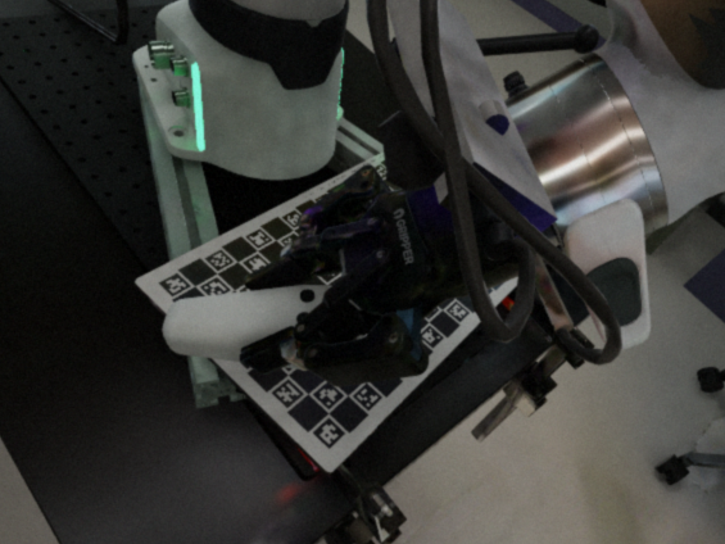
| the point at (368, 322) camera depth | 28.7 cm |
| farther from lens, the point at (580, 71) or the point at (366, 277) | The point at (366, 277) |
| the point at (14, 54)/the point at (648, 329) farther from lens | The point at (14, 54) |
